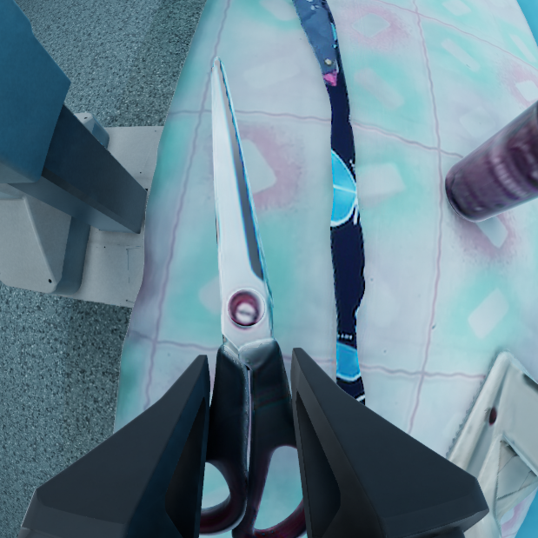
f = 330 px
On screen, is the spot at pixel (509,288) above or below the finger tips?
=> above
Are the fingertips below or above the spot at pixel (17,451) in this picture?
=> above
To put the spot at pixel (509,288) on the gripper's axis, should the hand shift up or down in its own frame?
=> down
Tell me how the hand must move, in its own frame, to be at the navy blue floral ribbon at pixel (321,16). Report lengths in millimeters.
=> 60 millimetres right / 166 millimetres up / 196 millimetres forward
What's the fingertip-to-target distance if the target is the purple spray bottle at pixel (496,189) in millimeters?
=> 160 millimetres
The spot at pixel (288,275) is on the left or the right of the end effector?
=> right
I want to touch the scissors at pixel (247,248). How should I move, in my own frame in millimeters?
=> 1 millimetre left / 38 millimetres up / 14 millimetres forward
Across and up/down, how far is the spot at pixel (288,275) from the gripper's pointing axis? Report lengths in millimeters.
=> 24 millimetres right / 10 millimetres down
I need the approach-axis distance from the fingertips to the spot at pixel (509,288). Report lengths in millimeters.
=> 75 millimetres
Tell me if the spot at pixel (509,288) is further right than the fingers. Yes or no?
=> yes
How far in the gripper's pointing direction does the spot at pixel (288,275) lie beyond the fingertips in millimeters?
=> 85 millimetres
